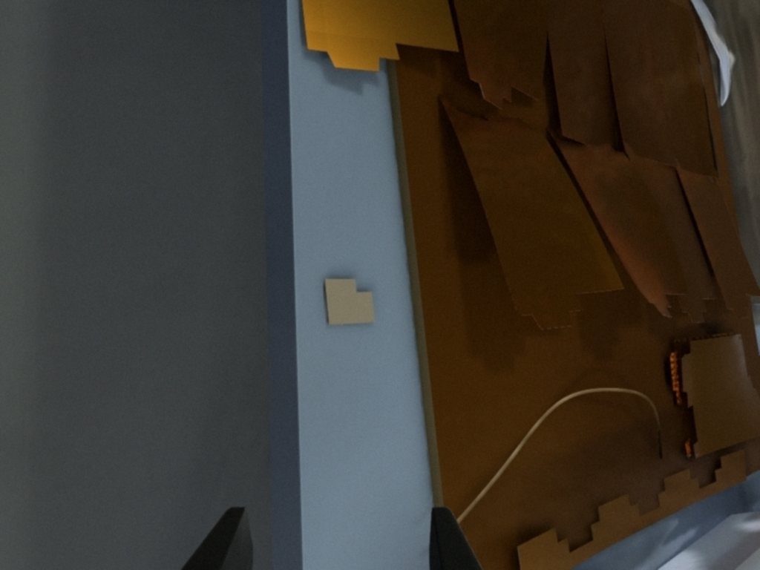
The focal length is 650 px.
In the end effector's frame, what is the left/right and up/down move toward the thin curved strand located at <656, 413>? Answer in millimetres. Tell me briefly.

You'd move 184 mm to the right and 185 mm down.

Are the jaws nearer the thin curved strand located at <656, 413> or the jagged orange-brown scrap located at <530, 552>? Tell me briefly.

The jagged orange-brown scrap — that one's closer.

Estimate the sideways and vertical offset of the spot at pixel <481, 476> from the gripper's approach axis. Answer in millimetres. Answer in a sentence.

Move the gripper 57 mm to the right and 145 mm down.

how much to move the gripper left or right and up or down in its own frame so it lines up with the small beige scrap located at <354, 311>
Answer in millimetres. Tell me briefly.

It's 4 mm to the left and 59 mm down.

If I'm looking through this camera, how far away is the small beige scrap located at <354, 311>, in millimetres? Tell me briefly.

It's roughly 290 mm from the lens.

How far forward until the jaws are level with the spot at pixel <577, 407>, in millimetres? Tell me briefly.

Roughly 209 mm ahead of the tips.

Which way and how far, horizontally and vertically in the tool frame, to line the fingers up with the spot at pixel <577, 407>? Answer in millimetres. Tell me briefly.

It's 124 mm to the right and 158 mm down.

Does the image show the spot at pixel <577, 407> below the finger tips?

No.

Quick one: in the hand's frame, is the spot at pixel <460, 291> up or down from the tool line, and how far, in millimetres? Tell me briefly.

You'd move 73 mm down.

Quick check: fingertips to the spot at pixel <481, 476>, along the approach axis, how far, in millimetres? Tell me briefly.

Approximately 145 mm.

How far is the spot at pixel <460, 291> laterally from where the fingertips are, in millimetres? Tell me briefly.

I'd say 48 mm to the right.

